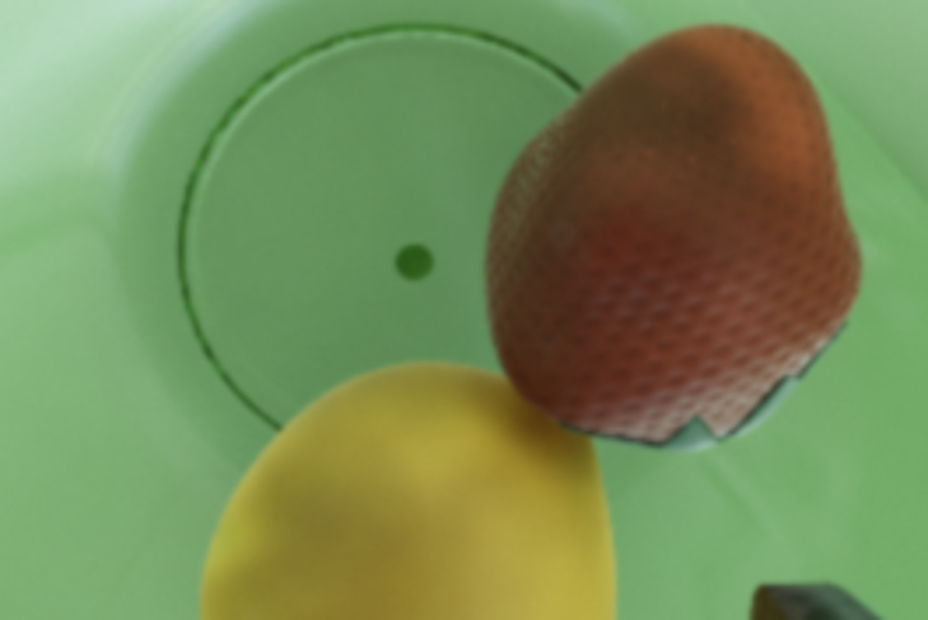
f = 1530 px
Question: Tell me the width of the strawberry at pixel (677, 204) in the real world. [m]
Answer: 0.047 m

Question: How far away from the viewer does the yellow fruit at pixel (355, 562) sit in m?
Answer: 0.177 m

